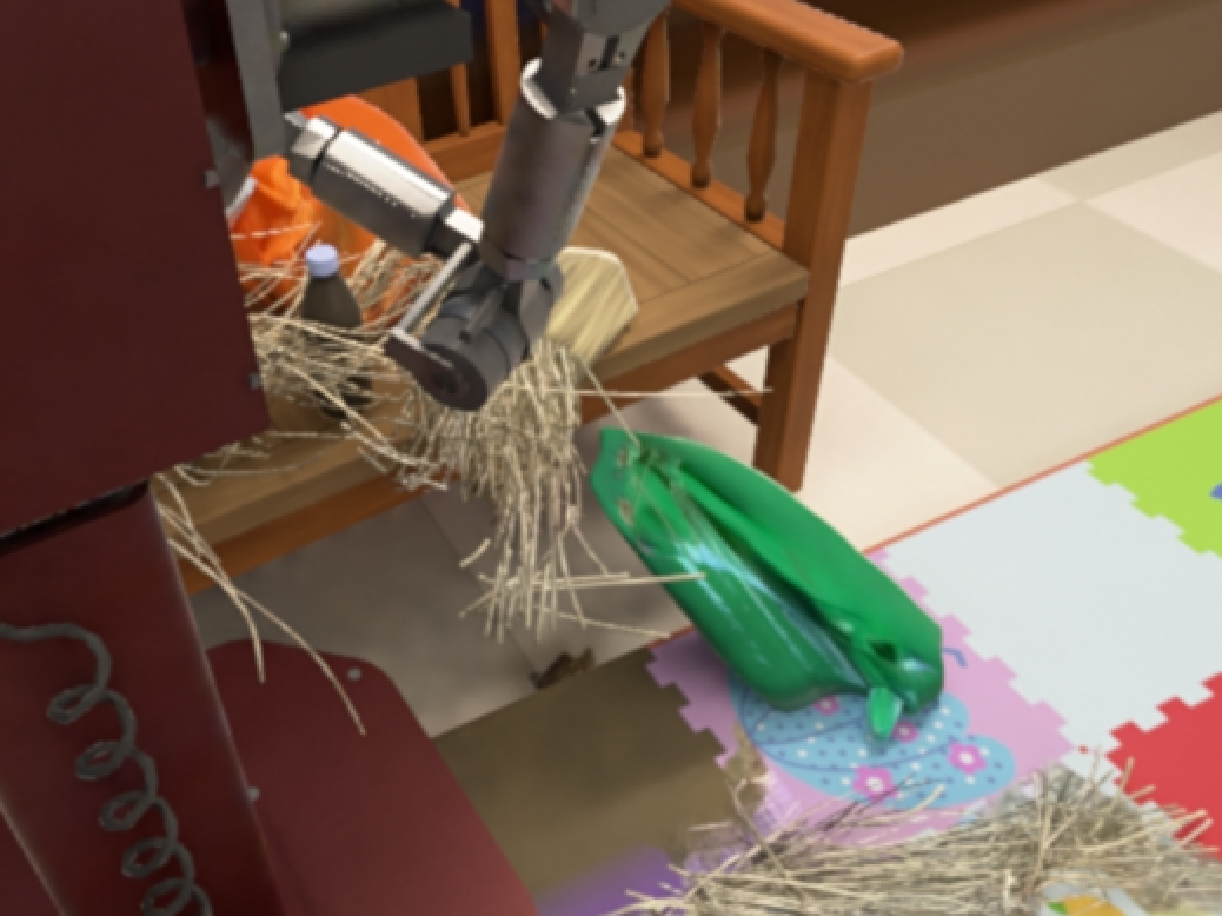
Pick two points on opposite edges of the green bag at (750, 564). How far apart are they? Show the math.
Actual span ≈ 52.6 cm
Edges: (605, 426), (905, 713)
Span in the image = √((905 − 605)² + (713 − 426)²) = 415 px
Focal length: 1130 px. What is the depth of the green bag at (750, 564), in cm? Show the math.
Distance = focal length × actual span ÷ span in the image = 1130 × 52.6 ÷ 415 = 143.2 cm
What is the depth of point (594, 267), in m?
1.440
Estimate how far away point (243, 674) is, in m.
1.154
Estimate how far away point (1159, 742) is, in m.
1.392
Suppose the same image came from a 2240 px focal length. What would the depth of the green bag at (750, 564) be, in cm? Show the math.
Distance = focal length × actual span ÷ span in the image = 2240 × 52.6 ÷ 415 = 283.9 cm
